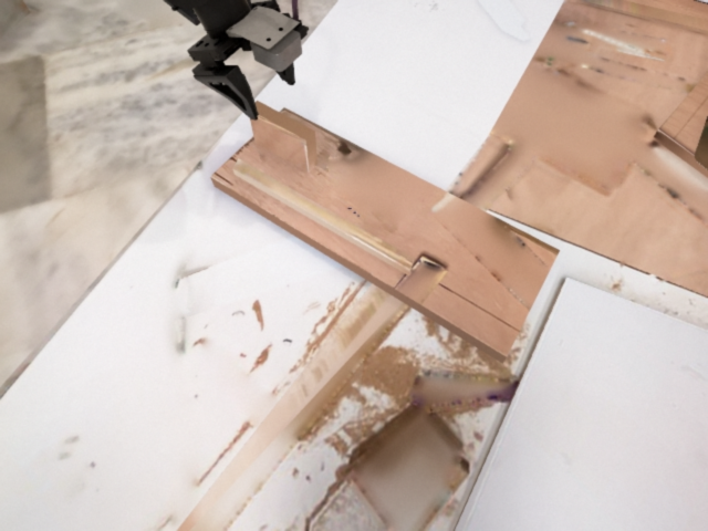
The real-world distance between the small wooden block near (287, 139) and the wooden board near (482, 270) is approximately 30.5 centimeters.
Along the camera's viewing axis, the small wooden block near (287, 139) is 73.0 centimeters out.
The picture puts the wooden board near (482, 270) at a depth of 67.9 centimeters.
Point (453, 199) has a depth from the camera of 73.3 centimeters.
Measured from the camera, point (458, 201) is 73.1 centimeters away.
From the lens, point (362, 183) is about 75.2 centimeters away.
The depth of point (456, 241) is 70.1 centimeters.
